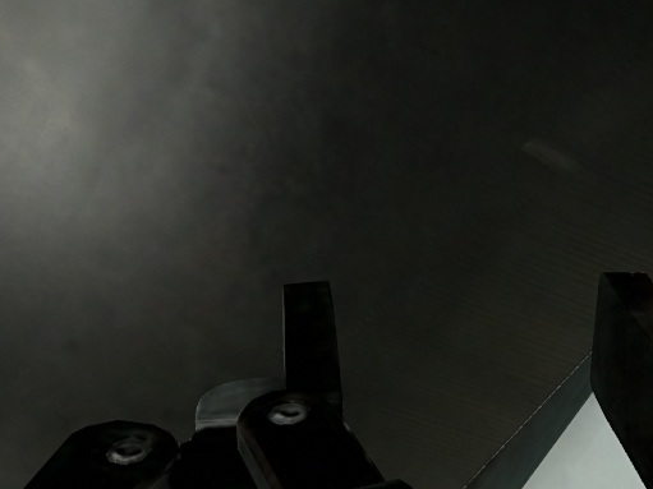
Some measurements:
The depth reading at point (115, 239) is 246 mm.
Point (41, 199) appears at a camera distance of 238 mm.
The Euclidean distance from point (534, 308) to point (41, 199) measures 123 mm.
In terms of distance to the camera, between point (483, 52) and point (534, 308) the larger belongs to point (534, 308).
